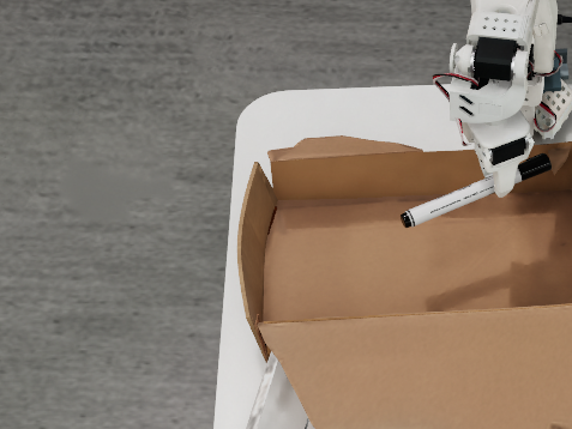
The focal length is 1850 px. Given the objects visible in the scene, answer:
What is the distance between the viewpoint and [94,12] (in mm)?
3065

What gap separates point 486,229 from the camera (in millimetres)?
1735

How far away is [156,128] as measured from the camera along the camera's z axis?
2883mm

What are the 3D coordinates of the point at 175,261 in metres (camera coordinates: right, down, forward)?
(-0.161, 0.069, 2.706)

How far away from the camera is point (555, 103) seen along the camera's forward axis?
1.807 meters

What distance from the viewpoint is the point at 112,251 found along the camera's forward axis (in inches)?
107.47

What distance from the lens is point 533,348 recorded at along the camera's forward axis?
1.584 meters

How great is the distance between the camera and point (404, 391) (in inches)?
62.16

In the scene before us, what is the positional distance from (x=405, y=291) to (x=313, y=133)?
0.223 meters

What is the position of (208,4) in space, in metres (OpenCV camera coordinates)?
(-0.127, -0.345, 3.057)

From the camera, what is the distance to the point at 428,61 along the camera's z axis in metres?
2.931

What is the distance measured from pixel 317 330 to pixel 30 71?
1.489 meters
